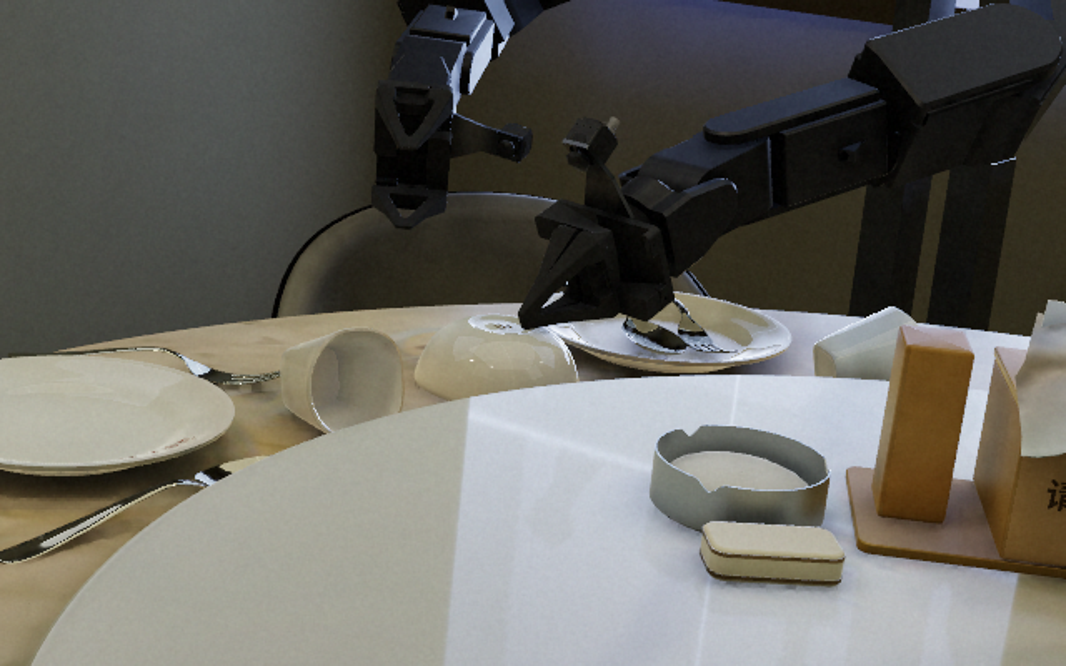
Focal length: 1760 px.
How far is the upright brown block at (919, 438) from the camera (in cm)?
98.0
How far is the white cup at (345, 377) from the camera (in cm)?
117.3
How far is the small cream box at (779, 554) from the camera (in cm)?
90.4
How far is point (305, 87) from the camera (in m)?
3.002
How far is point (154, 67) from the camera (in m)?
2.661
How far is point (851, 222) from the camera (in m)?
2.884
